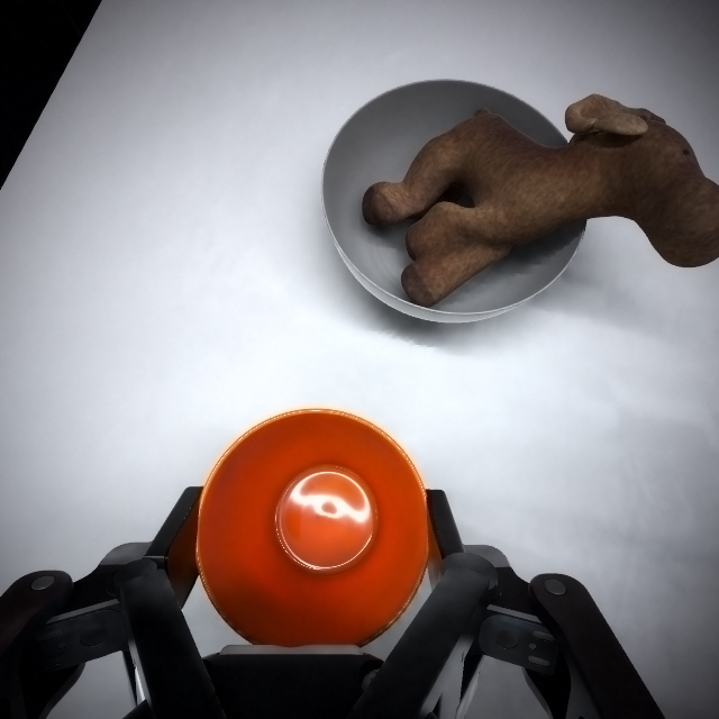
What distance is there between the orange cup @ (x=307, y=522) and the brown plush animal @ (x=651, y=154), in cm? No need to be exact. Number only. 25
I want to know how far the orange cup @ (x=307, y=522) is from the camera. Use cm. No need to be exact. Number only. 23
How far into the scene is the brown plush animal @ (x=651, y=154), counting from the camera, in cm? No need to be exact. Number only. 24
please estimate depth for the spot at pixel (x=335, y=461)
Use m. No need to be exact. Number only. 0.23
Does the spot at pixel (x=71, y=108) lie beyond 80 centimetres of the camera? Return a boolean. false
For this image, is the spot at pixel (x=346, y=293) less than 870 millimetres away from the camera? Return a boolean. true
